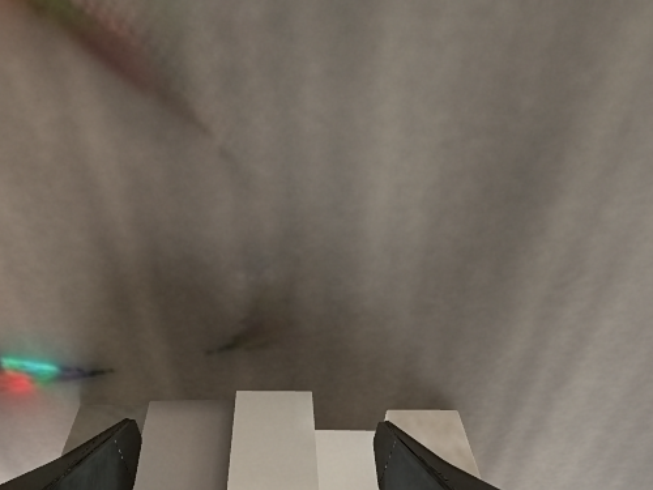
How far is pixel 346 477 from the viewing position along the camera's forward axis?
0.14 meters

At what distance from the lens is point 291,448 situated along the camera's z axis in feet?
0.45

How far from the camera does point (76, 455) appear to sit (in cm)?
9.7

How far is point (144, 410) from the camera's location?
154 mm

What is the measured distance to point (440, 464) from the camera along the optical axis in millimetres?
102

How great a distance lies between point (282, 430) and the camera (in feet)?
0.47

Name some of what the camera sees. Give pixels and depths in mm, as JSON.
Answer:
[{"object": "pale plank", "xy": [272, 467], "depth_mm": 129}]
